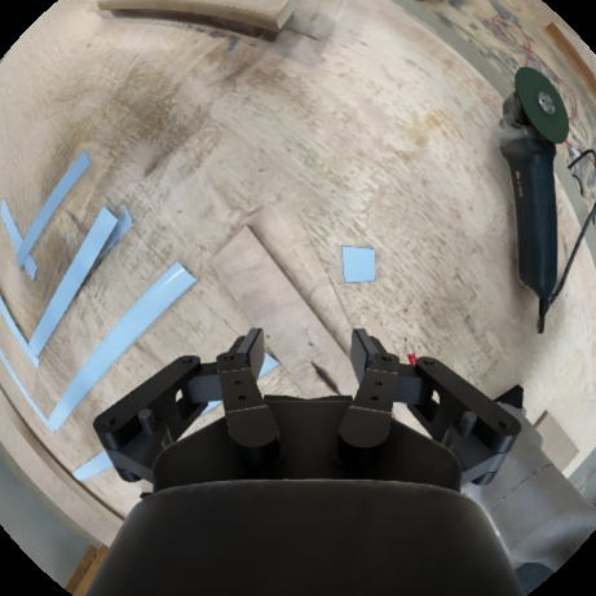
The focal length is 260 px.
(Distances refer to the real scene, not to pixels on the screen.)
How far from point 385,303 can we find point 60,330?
1.732ft

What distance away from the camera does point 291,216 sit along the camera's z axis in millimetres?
273

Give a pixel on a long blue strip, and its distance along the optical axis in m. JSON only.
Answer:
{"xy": [100, 358], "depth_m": 0.324}

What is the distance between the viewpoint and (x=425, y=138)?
243mm

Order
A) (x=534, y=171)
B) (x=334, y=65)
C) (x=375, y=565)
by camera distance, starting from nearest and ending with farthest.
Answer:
(x=375, y=565) < (x=534, y=171) < (x=334, y=65)

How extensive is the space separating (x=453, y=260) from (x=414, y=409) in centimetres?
23.7

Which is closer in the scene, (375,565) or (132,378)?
(375,565)

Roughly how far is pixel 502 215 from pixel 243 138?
1.107 ft

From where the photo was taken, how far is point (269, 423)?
6.0 centimetres

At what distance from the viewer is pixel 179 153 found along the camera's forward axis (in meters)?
0.26

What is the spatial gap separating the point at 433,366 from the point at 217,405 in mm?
311

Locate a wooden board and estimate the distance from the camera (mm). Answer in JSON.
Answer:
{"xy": [266, 294], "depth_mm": 275}

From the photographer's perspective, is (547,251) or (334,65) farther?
(334,65)

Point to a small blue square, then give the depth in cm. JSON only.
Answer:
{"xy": [357, 269], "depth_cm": 28.0}

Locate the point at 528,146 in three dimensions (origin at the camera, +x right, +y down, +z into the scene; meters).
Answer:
(0.258, -0.168, 0.175)

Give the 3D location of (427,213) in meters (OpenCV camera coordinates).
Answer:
(0.148, -0.096, 0.264)

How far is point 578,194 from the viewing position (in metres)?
0.24

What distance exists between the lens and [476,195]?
0.25m

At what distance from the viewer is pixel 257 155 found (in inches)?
10.22

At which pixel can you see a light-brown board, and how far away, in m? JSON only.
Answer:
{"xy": [239, 12], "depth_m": 0.162}

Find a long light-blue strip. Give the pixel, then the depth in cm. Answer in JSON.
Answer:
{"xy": [83, 266], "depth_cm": 28.8}

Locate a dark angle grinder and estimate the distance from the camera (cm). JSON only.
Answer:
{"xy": [533, 188], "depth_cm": 19.5}

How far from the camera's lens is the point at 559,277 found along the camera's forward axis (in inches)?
10.44
